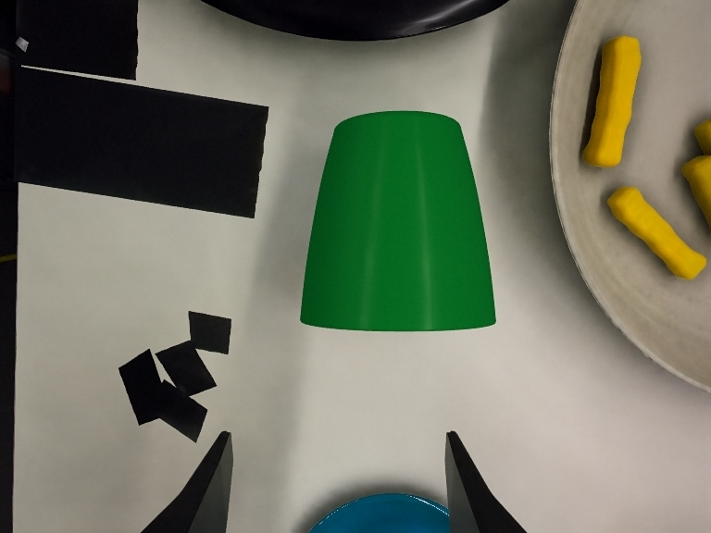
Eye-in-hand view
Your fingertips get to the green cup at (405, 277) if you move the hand 2 cm right, 5 cm up and 3 cm forward.
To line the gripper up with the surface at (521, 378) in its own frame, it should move 9 cm right and 3 cm down.
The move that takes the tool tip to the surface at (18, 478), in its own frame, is 16 cm left, 8 cm down and 8 cm forward.
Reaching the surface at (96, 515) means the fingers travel 12 cm left, 10 cm down and 7 cm forward.
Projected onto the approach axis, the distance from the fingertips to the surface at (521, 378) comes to 9 cm.
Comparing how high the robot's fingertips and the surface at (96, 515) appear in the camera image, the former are higher.
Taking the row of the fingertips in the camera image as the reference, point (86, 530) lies below it.
